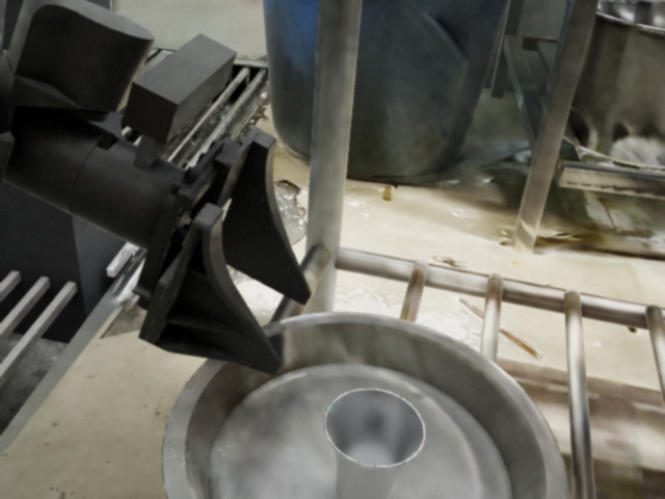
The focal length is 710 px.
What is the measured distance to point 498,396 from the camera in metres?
0.531

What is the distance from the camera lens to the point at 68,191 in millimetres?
419

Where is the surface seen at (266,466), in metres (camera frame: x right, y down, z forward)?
(-0.046, 0.151, 0.491)

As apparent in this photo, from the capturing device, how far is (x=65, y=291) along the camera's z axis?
0.861m

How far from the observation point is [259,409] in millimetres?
533

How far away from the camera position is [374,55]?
988 mm

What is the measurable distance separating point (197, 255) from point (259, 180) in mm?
86

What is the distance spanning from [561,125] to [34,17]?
2.154ft

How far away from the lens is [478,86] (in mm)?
1107

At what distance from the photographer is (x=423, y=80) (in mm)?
1018

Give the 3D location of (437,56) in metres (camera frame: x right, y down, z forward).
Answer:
(0.150, -0.274, 1.002)

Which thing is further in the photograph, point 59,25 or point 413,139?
point 413,139

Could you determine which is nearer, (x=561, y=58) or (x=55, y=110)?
(x=55, y=110)

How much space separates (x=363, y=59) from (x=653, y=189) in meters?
0.422

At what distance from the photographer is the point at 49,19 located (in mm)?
382

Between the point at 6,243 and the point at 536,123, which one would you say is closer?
the point at 6,243

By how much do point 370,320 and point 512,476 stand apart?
16.2 centimetres
